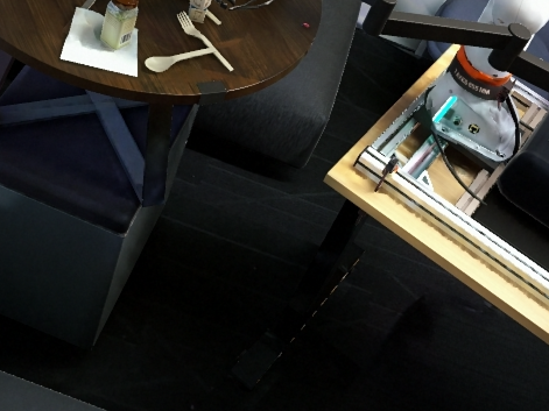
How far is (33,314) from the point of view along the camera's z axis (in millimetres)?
2250

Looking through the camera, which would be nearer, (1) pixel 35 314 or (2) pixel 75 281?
(2) pixel 75 281

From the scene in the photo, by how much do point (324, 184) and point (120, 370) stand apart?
994mm

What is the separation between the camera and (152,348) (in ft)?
8.007

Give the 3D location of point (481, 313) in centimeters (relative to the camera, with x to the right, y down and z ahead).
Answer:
(65.5, 34.2, 286.4)

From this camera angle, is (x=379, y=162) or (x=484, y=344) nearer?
(x=379, y=162)

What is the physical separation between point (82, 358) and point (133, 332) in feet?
0.525

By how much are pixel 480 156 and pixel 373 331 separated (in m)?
0.966

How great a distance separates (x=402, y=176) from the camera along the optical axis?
1.788 meters

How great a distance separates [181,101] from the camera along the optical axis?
1.573 metres

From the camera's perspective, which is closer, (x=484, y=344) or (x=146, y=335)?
(x=146, y=335)

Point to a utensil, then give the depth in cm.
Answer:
[166, 62], 159.1 cm

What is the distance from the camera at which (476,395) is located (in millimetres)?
2662

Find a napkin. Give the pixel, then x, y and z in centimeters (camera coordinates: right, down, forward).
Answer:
(75, 47), at (-34.1, -27.1, 154.2)

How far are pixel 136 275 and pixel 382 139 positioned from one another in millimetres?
1014

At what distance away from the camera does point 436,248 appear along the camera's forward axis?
5.719ft

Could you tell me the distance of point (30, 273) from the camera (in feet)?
6.962

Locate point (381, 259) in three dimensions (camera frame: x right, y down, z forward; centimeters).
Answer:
(34.1, 17.1, 288.3)

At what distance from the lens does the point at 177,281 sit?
260.0 cm

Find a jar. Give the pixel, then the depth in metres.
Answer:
[117, 32], 1.539 metres
